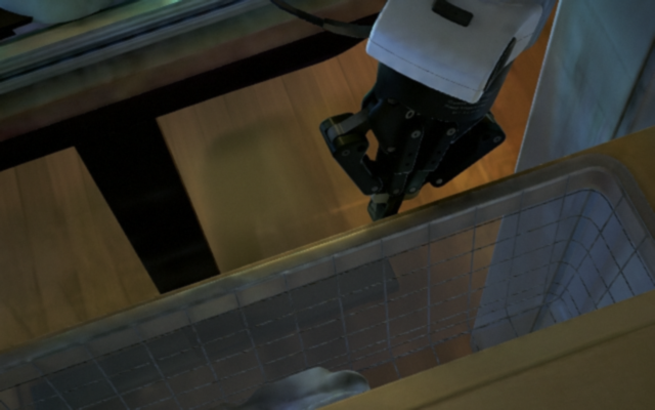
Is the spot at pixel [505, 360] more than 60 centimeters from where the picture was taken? nope
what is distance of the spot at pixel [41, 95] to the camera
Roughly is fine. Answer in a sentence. The depth of the spot at pixel [41, 95] is 78 centimeters.
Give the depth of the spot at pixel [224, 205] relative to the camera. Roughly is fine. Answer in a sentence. Relative to the camera, the spot at pixel [224, 205] sits at a depth of 168 centimeters.
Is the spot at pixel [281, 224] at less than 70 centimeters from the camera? nope
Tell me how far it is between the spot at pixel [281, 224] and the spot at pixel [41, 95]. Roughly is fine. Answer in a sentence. distance from the spot at pixel [281, 224] to the spot at pixel [41, 95] is roughly 90 centimeters
